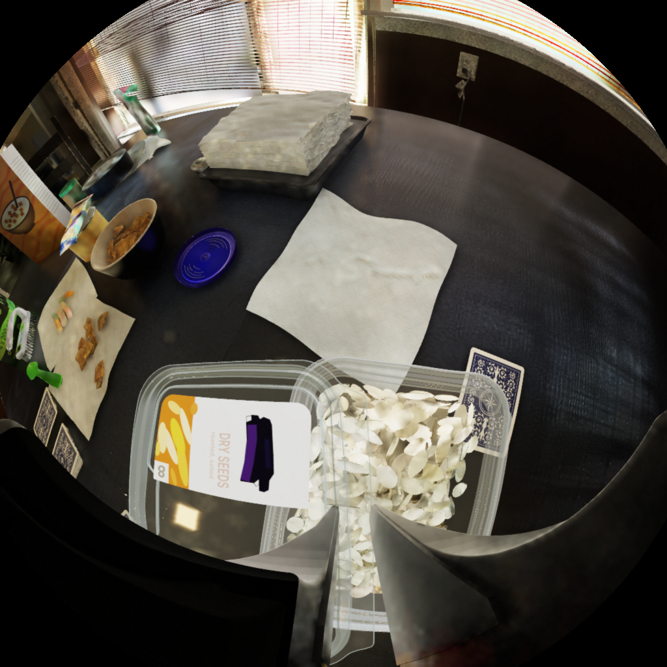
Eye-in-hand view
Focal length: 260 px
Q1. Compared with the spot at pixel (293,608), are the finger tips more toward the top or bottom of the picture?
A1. Top

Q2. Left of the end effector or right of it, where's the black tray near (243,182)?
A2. Left

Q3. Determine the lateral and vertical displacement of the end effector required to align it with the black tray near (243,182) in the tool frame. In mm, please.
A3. Left 127 mm, up 216 mm

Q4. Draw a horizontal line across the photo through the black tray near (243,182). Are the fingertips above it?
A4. No

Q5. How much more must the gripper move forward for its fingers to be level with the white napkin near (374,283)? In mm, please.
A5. 179 mm

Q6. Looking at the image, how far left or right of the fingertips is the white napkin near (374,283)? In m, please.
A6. Right 0.031 m

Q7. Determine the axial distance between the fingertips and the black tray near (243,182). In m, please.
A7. 0.262 m

